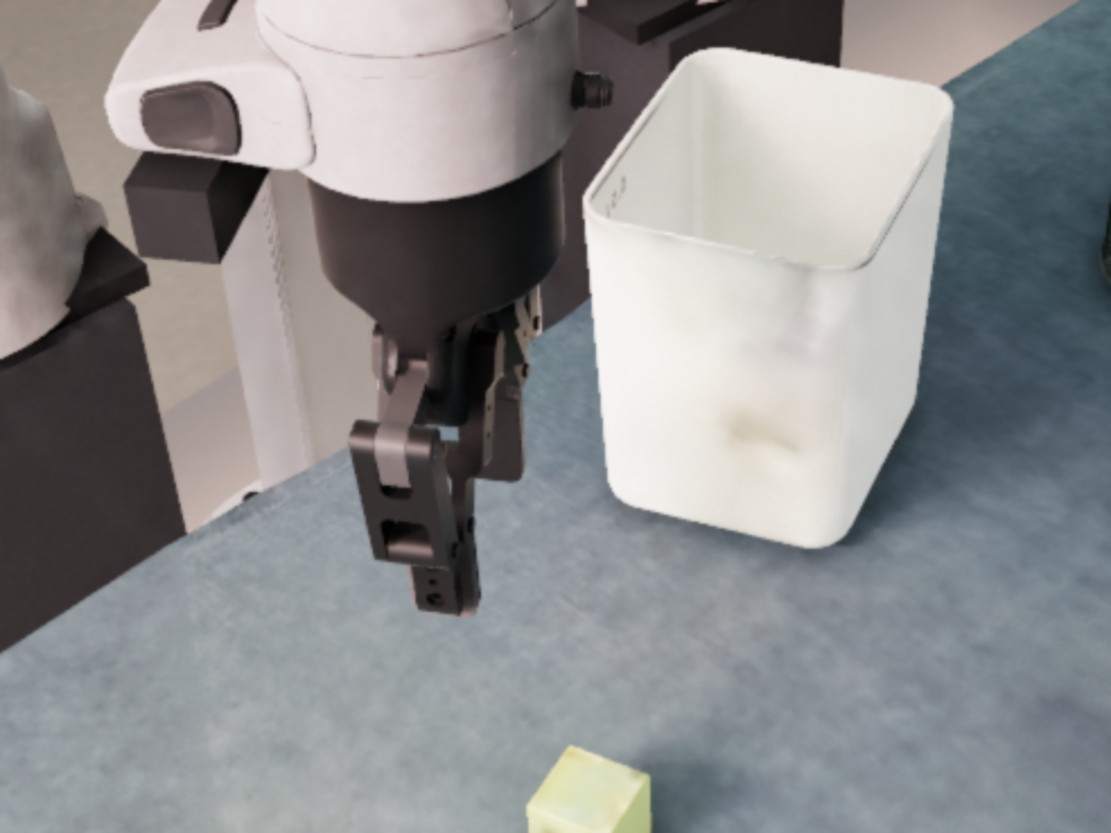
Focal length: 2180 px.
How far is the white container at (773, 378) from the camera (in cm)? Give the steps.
Real size ≈ 20.3 cm
Edge pixels: (718, 528), (781, 56)
Apparent size = √((781 − 718)² + (528 − 56)²) = 476 px
Depth = focal length × real size ÷ apparent size = 2180 × 20.3 ÷ 476 = 93.0 cm
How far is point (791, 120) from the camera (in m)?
0.95
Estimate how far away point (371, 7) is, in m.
0.56
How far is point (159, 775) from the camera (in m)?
0.88
